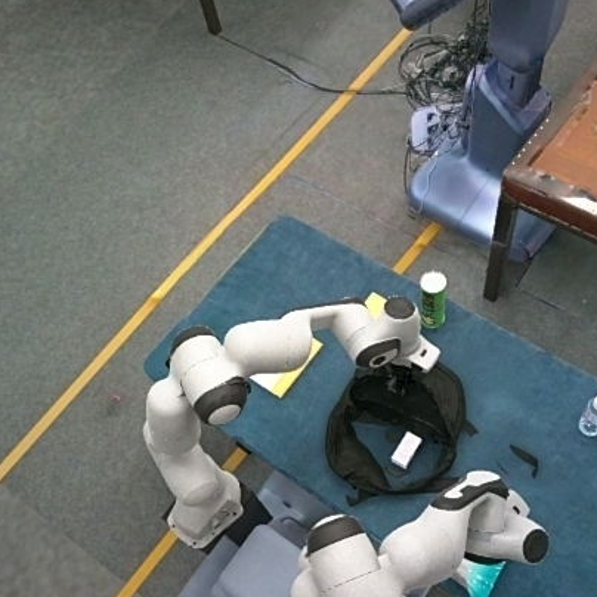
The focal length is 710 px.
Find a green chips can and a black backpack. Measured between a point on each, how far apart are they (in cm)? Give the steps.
Green chips can: at (433, 284), depth ≈ 193.5 cm
Black backpack: at (448, 410), depth ≈ 195.1 cm
Gap across the image ≈ 34.6 cm
Depth gap = 195.1 - 193.5 = 1.6 cm
Straight-line distance = sqrt(gap across the image^2 + depth gap^2) = sqrt(34.6^2 + 1.6^2) = 34.6 cm
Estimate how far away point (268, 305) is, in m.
2.233
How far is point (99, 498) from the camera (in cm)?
287.7
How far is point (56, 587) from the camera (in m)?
2.749
